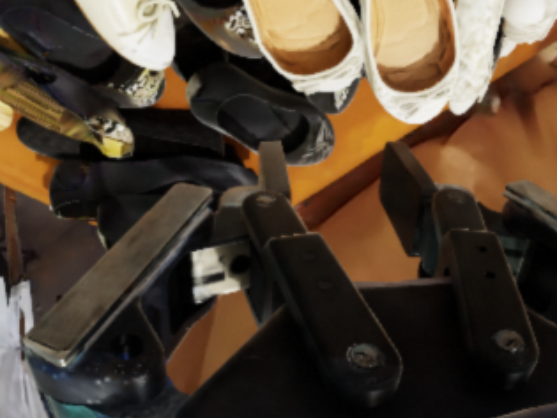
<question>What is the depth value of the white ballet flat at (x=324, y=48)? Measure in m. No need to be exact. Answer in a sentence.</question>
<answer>I'd estimate 0.45 meters.</answer>
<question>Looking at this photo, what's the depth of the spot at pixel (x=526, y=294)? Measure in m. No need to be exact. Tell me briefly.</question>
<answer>Somewhere near 0.13 meters.</answer>
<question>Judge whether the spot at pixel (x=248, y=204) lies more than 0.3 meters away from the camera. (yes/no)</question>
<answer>no</answer>
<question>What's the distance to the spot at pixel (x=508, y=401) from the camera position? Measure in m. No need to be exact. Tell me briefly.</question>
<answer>0.08 meters.</answer>
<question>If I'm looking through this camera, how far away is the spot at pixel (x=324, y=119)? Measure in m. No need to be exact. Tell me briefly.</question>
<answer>Around 0.58 meters.</answer>
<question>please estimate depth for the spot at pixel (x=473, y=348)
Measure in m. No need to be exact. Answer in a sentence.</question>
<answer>The depth is 0.08 meters.</answer>
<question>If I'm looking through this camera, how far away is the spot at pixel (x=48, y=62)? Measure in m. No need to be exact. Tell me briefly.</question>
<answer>Maybe 0.42 meters.</answer>
